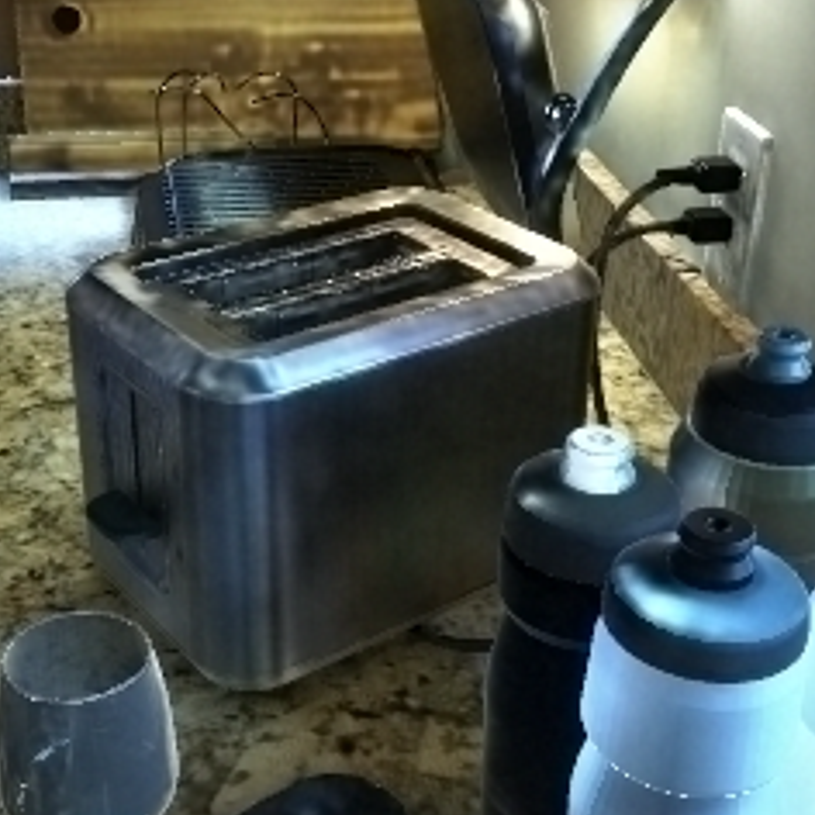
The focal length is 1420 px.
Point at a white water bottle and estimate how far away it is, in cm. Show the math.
Pixel: (685, 751)
Edge pixels: (577, 762), (779, 788)
Span in the image = √((779 − 577)² + (788 − 762)²) = 204 px
Physical span ≈ 7.0 cm
Distance from the camera = focal length × physical span ÷ span in the image = 1420 × 7.0 ÷ 204 = 48.7 cm
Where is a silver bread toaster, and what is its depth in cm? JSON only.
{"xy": [288, 533], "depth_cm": 69.4}
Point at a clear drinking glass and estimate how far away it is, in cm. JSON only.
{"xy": [84, 702], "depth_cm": 60.8}
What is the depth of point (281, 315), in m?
0.753
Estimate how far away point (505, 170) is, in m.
1.074
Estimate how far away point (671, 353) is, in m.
1.041
